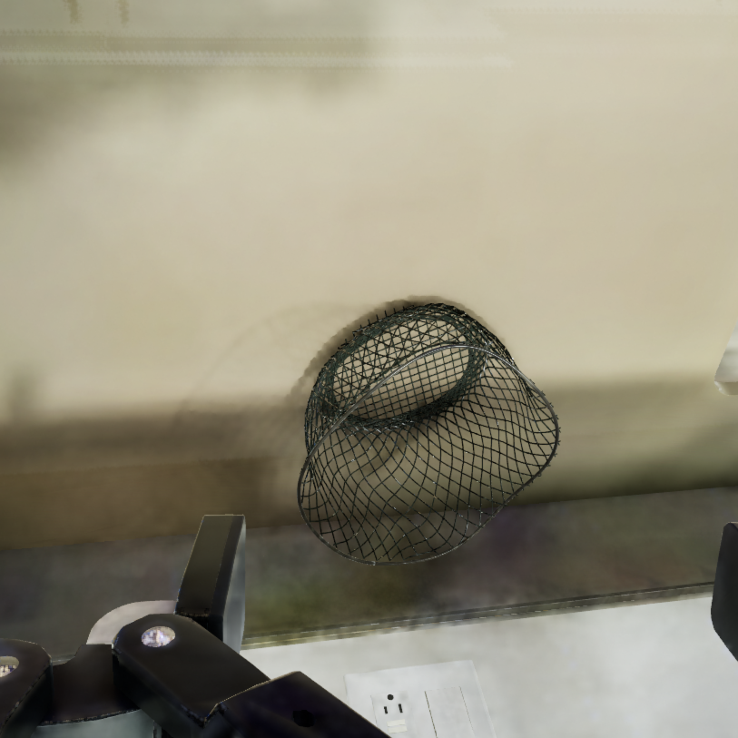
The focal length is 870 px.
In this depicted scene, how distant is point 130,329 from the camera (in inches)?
24.86

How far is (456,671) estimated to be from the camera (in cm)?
70.7

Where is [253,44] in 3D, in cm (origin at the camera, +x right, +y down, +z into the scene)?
(-6.9, -19.4, 52.6)

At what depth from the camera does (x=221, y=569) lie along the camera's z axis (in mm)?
130

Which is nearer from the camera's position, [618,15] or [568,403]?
[618,15]

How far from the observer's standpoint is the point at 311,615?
0.732 metres

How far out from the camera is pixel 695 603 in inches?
31.05

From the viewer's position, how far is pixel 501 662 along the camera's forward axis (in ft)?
2.372

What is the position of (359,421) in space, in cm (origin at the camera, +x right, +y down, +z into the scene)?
(-0.8, 4.4, 72.4)

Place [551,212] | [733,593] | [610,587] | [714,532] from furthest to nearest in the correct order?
1. [714,532]
2. [610,587]
3. [551,212]
4. [733,593]

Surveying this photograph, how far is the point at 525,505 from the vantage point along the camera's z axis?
0.833 metres

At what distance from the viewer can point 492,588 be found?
2.516ft

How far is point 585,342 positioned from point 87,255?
39.5cm

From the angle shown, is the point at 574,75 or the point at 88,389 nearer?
the point at 574,75

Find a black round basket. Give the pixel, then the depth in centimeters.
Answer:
[413,313], 64.5 centimeters

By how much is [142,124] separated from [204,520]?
448mm

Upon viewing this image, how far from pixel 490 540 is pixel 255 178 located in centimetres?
40.7

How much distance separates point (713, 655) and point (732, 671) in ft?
0.061
